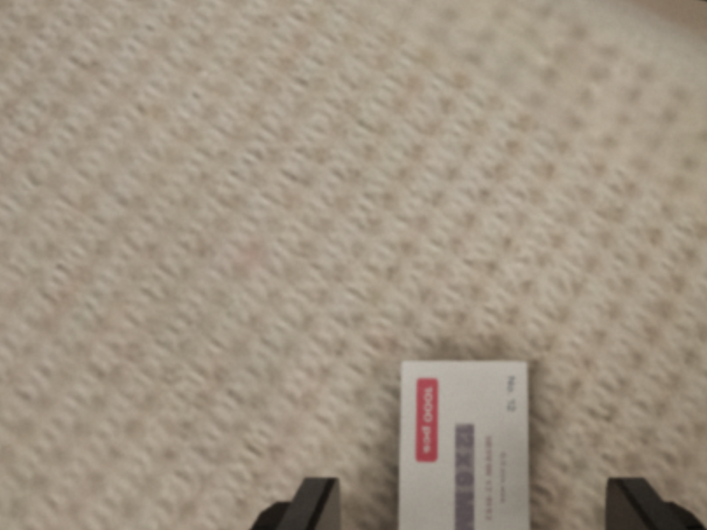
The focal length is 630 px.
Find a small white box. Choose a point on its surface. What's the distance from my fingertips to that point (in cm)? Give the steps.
Where the fingertips would meet: at (473, 526), depth ≈ 13.1 cm
Small white box: at (490, 515), depth ≈ 14.3 cm
Forward = object depth − fingertip depth = 14.3 − 13.1 = 1.2 cm
Right of the fingertips ≈ 0.5 cm
Down from the fingertips ≈ 0.2 cm
Straight-line distance = √(forward² + right² + down²) = √(1.2² + 0.5² + 0.2²) = 1.3 cm
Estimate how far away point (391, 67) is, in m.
0.180
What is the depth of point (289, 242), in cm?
17.2
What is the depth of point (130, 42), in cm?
18.0
